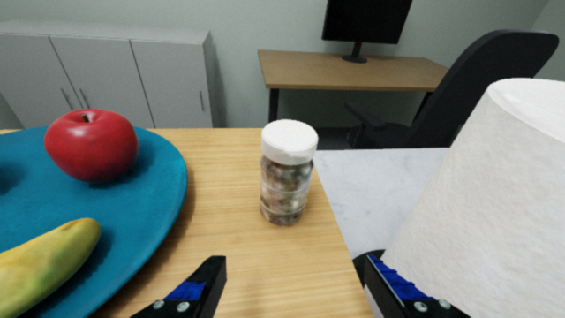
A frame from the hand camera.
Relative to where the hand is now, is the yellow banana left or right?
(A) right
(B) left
(B) left
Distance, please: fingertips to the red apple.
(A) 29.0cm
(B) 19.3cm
(B) 19.3cm
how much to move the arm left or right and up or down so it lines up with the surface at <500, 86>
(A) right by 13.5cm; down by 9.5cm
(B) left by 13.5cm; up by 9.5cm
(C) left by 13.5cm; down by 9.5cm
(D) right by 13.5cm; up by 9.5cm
(D) right by 13.5cm; up by 9.5cm
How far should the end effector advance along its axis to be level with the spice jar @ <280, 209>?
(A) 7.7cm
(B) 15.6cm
(A) 7.7cm
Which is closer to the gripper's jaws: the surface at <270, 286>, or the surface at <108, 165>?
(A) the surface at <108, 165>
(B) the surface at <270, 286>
(B) the surface at <270, 286>
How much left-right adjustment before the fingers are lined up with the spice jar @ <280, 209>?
left by 0.8cm
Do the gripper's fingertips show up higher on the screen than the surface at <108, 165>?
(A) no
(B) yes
(A) no
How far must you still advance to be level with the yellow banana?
1.1cm
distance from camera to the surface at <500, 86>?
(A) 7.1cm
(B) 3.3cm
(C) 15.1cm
(C) 15.1cm
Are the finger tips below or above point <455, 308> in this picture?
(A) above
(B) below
(A) above
